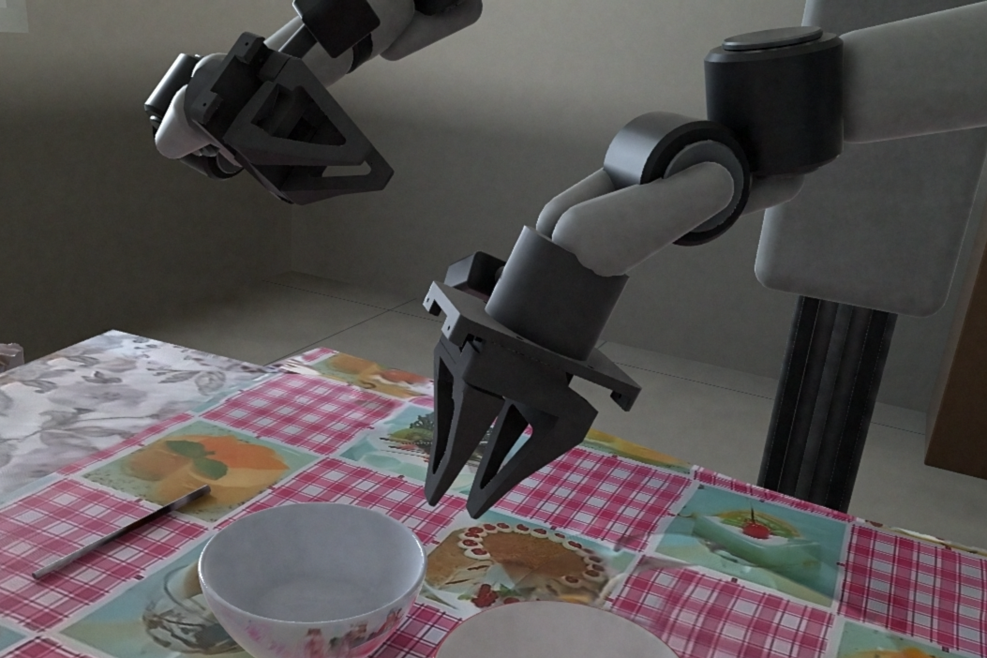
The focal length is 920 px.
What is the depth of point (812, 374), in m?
0.993
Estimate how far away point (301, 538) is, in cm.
52.4
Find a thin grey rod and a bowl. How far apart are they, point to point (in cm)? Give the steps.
Thin grey rod: pixel (153, 517), depth: about 58.5 cm
Bowl: pixel (286, 567), depth: about 51.9 cm
Gap across the image: about 10.2 cm
Depth gap = 58.5 - 51.9 = 6.6 cm
Straight-line distance = sqrt(gap across the image^2 + depth gap^2) = sqrt(10.2^2 + 6.6^2) = 12.1 cm
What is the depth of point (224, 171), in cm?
71.9
